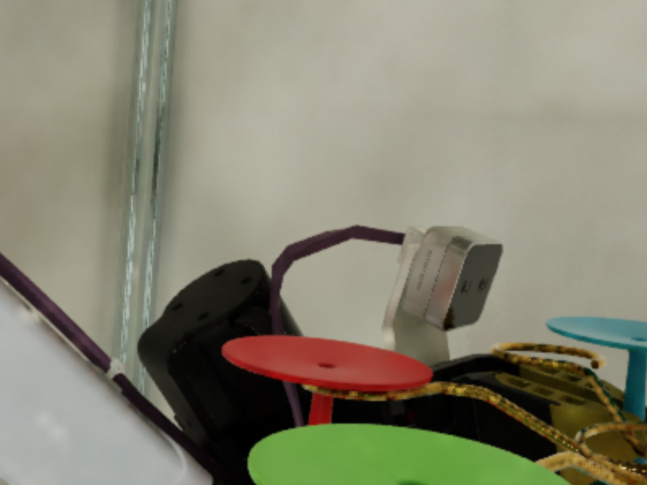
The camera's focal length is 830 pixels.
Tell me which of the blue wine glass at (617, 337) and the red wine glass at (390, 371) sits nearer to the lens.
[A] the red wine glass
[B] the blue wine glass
A
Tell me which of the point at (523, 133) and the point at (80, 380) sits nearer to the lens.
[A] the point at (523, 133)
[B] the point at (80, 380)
B
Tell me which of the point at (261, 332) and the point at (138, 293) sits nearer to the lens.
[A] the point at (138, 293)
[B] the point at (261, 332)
B
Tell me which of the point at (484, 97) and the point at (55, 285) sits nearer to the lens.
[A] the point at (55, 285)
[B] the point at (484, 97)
B
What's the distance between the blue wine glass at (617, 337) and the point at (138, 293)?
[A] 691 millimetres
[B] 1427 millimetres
A
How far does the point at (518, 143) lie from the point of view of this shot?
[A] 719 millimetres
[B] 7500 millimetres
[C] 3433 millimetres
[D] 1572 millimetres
A
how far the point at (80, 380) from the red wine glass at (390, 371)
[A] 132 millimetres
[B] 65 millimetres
A
